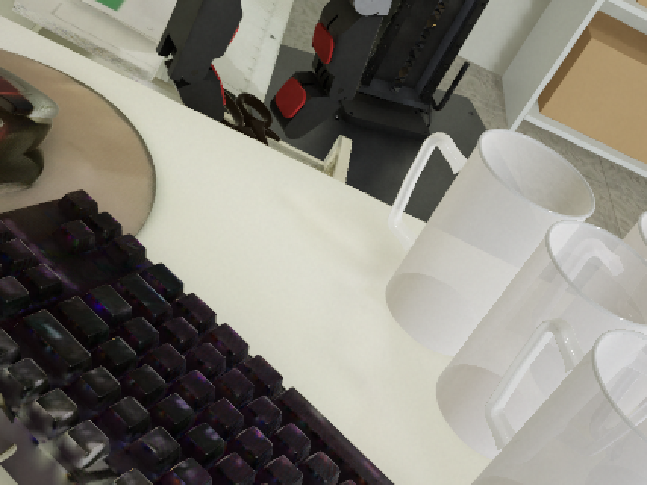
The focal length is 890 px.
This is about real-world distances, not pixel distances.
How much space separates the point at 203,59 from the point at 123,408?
387 millimetres

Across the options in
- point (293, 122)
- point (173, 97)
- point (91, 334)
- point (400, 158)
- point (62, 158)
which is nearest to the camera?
point (91, 334)

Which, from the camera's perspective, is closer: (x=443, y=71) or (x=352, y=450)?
(x=352, y=450)

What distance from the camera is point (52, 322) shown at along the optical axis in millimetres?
406

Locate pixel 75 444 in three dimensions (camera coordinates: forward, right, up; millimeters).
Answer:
(363, -101, -82)

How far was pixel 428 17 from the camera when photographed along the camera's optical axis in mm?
1469

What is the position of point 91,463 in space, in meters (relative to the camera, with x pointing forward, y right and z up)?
(0.367, -0.095, -0.090)

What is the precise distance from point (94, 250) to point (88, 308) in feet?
0.19

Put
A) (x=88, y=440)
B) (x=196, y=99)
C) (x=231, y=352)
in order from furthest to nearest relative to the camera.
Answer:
(x=196, y=99) > (x=231, y=352) > (x=88, y=440)

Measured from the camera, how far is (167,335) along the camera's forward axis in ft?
1.43

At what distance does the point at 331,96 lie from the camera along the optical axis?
2.605 feet

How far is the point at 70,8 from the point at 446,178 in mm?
811

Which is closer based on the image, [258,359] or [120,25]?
[258,359]

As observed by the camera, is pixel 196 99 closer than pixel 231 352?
No

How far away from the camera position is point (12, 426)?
0.37 m

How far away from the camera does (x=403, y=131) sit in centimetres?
153.0

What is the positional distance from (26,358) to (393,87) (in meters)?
1.20

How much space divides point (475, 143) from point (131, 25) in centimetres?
92.1

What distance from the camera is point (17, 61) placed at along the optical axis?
1.979ft

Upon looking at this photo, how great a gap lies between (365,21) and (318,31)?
4.7 cm

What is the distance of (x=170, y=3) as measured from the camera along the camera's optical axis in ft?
3.00

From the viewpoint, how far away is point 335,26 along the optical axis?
0.76 m

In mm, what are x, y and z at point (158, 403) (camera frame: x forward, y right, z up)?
(398, -74, -72)
